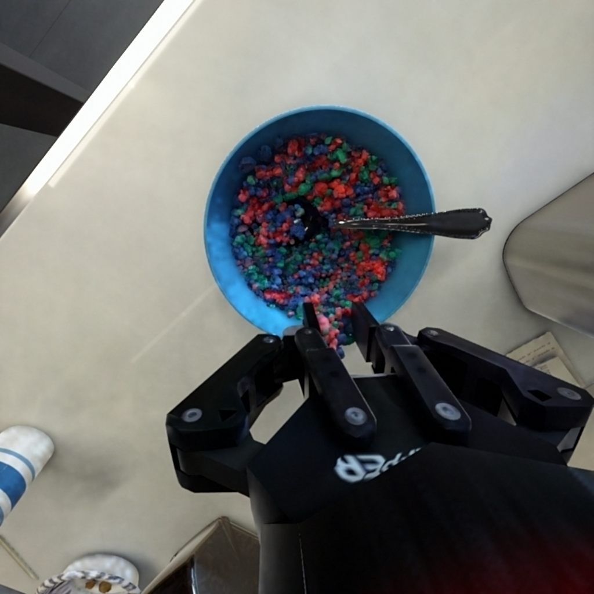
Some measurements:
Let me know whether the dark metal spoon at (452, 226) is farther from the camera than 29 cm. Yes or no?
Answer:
no
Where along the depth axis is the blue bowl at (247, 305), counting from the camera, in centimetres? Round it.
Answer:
About 23 cm.
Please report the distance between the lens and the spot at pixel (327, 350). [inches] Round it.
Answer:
4 in or so.
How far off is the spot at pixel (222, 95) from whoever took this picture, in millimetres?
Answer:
It's 225 mm away.
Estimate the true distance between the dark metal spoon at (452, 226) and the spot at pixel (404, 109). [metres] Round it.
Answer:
Close to 0.12 m.
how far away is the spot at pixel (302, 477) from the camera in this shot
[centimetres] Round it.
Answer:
The camera is 6 cm from the spot at pixel (302, 477).
